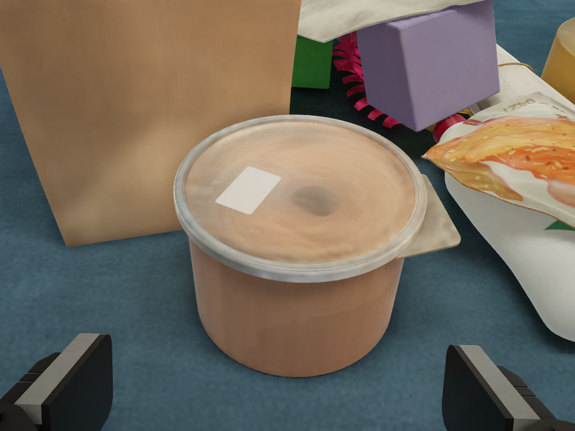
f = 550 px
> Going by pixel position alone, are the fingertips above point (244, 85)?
No
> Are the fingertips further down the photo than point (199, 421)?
No
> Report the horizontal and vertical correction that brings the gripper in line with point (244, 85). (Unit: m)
Left by 0.014 m, up by 0.076 m
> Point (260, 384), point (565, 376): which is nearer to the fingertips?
Point (260, 384)
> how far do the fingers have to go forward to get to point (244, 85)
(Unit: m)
Approx. 0.082 m
